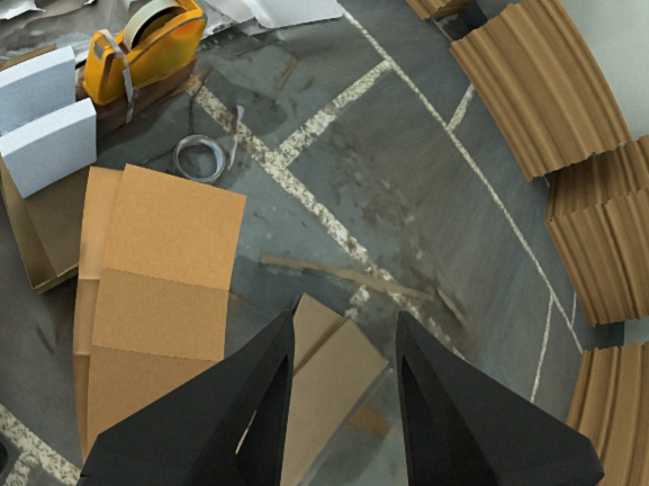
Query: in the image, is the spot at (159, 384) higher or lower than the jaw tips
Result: lower
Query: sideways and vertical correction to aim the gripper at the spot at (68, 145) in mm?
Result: left: 346 mm / up: 31 mm
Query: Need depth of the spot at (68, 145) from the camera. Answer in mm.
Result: approximately 325 mm
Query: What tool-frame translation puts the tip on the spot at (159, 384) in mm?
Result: left: 164 mm / down: 153 mm / forward: 82 mm
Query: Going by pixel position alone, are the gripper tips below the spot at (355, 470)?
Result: no
